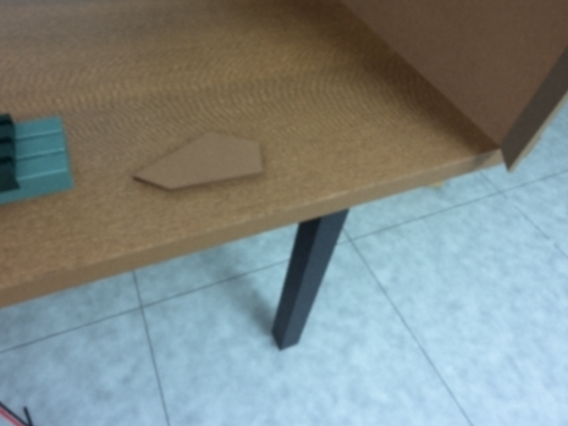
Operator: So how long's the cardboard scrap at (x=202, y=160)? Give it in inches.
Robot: 3.9 in
